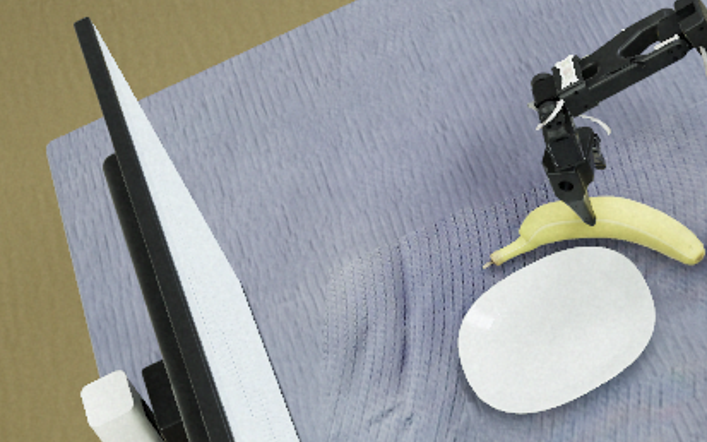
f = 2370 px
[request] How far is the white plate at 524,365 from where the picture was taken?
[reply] about 2.35 meters
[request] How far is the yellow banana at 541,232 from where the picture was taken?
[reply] about 2.45 meters
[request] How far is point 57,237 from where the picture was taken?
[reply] about 3.99 meters
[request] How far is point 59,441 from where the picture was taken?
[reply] about 3.63 meters
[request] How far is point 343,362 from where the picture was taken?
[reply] about 2.45 meters
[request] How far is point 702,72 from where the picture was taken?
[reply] about 2.57 meters
